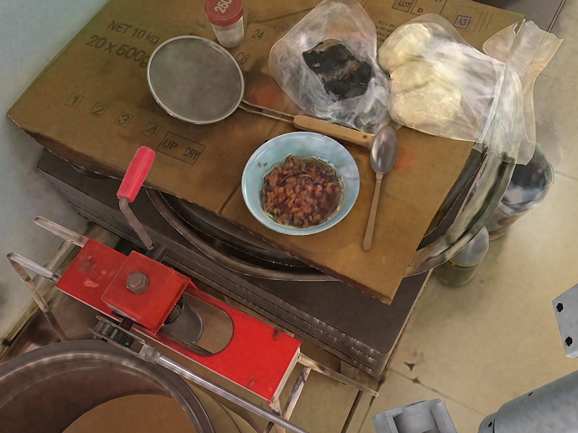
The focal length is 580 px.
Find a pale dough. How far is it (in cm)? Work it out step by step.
Position in the image: (450, 92)
Endpoints: (390, 58), (532, 95)
Size in pixels = sqrt((532 - 390)^2 + (95 - 58)^2) = 147 px
Actual size: about 23.9 cm
Depth = focal length * actual size / size in pixels = 580 * 23.9 / 147 = 94.3 cm
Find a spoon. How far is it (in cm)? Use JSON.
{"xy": [388, 152], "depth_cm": 93.7}
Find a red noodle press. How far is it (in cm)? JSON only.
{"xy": [143, 311], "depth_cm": 66.8}
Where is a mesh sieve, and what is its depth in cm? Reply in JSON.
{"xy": [176, 73], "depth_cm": 99.7}
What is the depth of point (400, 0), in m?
1.06
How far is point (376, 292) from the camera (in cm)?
84.7
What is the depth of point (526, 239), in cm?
176.6
